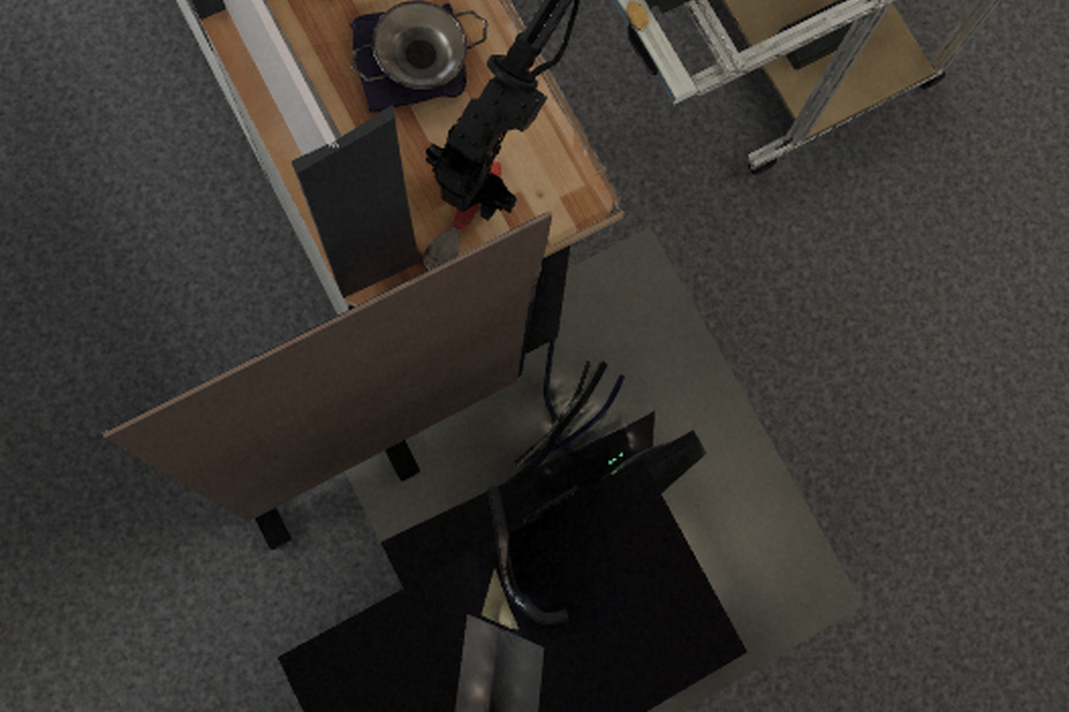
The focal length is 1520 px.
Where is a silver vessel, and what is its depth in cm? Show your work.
Position in the image: (426, 35)
Edge pixels: (413, 86), (427, 2)
Apparent size = √((427 - 413)² + (86 - 2)²) = 85 px
True size ≈ 9.0 cm
Distance = focal length · true size / apparent size = 1520 · 9.0 / 85 = 160.9 cm
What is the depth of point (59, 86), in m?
2.18
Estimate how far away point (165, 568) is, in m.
2.02
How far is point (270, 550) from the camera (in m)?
2.04
